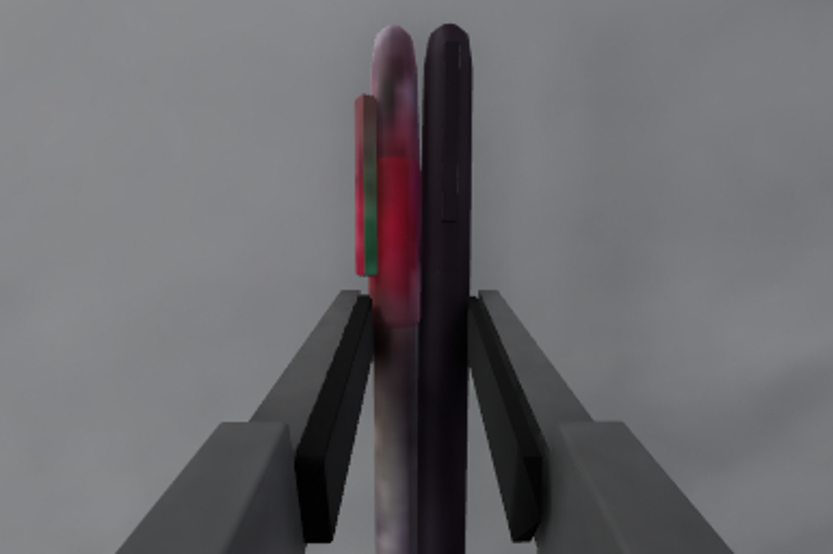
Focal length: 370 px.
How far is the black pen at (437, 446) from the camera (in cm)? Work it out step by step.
Physical size ~ 1.0 cm
Opposite edges: (418, 446), (467, 447)
Size in pixels = sqrt((467 - 418)**2 + (447 - 446)**2) = 49 px
Depth = focal length * physical size / size in pixels = 370 * 1.0 / 49 = 7.6 cm
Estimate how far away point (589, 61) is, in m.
0.125
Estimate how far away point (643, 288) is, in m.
0.134
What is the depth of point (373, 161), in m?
0.074
